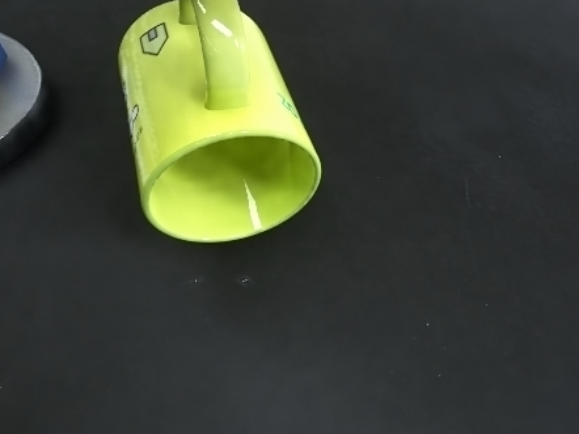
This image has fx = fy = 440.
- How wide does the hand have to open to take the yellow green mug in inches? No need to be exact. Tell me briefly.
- Somewhere near 3 inches.
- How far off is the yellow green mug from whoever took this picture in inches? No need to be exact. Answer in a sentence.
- It's 8 inches away.
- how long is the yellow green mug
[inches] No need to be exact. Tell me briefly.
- Roughly 5 inches at its longest.
